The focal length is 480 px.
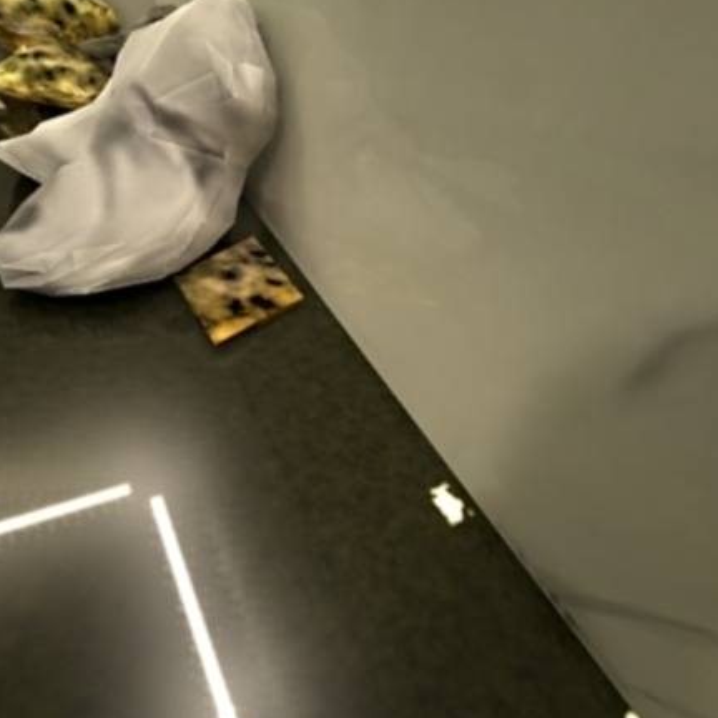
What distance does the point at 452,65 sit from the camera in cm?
16.8

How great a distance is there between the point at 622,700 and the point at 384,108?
9.56 inches

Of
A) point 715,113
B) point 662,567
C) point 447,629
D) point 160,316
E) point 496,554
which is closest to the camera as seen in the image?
point 715,113

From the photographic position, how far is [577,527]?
0.156 metres

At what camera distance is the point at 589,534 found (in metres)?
0.153

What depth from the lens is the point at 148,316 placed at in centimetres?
25.1

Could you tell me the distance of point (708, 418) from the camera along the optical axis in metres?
0.113

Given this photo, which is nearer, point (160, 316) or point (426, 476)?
point (426, 476)

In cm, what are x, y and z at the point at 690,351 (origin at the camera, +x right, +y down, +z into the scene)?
(8.7, -0.2, 11.4)

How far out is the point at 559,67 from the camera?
13.3 centimetres

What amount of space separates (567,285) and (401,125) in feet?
0.340

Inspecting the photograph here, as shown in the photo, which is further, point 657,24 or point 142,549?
point 142,549

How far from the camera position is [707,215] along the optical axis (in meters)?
0.106

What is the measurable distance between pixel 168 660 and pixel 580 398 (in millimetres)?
145

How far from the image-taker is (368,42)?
0.208m

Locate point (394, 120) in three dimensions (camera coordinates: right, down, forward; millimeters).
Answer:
(17, -100, 202)

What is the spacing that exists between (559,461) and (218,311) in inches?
7.16
